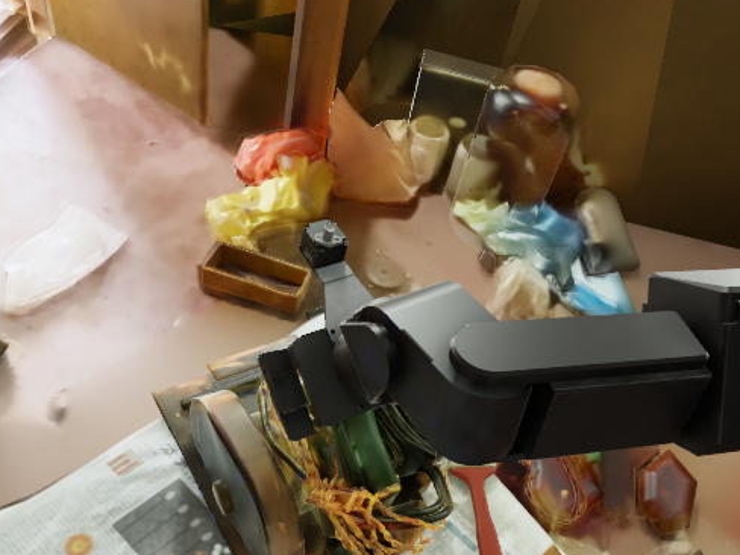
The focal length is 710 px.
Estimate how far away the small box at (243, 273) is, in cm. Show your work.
Real span ≈ 26.9 cm
Opposite edges: (206, 262), (306, 293)
Span in pixels = √((306 - 206)² + (293 - 262)²) = 105 px
Depth = focal length × real span / span in pixels = 710 × 26.9 / 105 = 181.9 cm
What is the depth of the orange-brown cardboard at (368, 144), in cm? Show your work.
Real span ≈ 24.7 cm
Opposite edges: (327, 144), (407, 144)
Span in pixels = 407 - 327 = 80 px
Depth = focal length × real span / span in pixels = 710 × 24.7 / 80 = 219.2 cm
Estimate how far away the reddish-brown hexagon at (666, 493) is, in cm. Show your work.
Real span ≈ 15.8 cm
Opposite edges: (646, 467), (689, 522)
Span in pixels = √((689 - 646)² + (522 - 467)²) = 70 px
Depth = focal length × real span / span in pixels = 710 × 15.8 / 70 = 160.3 cm
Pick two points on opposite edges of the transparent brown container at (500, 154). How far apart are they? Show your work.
Real span ≈ 26.4 cm
Opposite edges: (470, 144), (556, 172)
Span in pixels = √((556 - 470)² + (172 - 144)²) = 90 px
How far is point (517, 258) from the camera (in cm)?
212.3
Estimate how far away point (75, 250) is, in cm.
180.8
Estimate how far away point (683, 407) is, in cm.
41.8
